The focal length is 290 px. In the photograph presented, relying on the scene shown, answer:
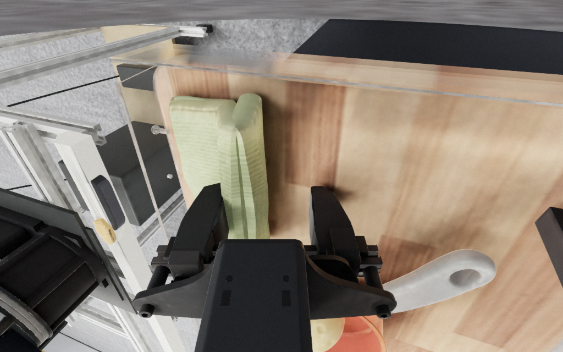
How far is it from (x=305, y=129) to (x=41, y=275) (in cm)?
30.5

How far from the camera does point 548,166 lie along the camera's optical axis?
119 mm

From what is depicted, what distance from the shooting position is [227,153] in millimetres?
128

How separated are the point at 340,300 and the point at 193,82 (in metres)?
0.13

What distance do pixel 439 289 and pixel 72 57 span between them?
605 millimetres

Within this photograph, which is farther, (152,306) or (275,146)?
(275,146)

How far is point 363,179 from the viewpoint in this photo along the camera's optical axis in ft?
0.50

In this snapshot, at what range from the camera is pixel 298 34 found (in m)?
0.70

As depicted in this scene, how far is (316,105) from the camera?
0.455 feet

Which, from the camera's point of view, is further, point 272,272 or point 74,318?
point 74,318

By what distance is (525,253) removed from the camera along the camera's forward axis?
144 millimetres

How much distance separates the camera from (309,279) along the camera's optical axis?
0.333ft

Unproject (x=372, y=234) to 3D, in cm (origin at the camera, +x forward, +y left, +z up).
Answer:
(17.1, -5.3, -3.4)

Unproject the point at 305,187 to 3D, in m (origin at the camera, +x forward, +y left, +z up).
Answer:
(0.169, -0.014, -0.007)

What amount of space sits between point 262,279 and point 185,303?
4.7cm

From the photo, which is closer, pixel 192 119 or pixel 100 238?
pixel 192 119

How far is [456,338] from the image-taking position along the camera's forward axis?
196mm
